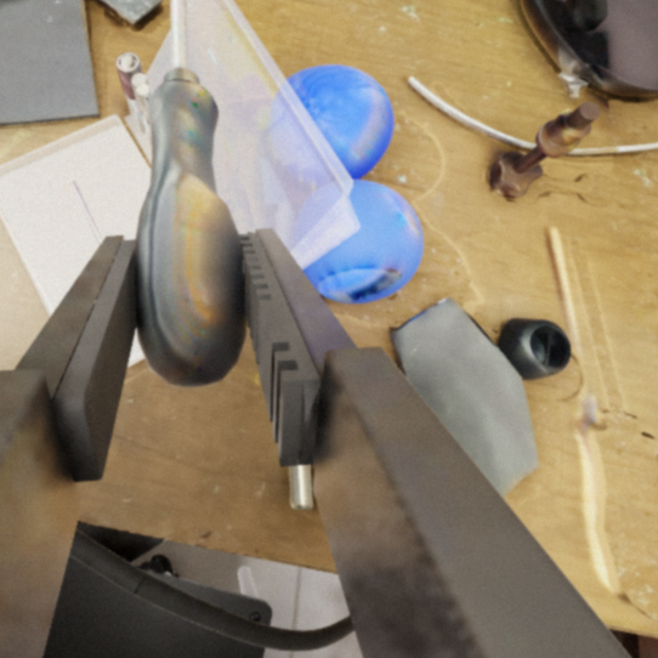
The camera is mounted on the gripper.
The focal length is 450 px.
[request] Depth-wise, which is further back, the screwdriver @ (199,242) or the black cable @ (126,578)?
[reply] The black cable.
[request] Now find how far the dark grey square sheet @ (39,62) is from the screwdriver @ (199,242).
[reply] 0.173 metres.
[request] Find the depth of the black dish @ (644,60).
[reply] 0.258 metres.
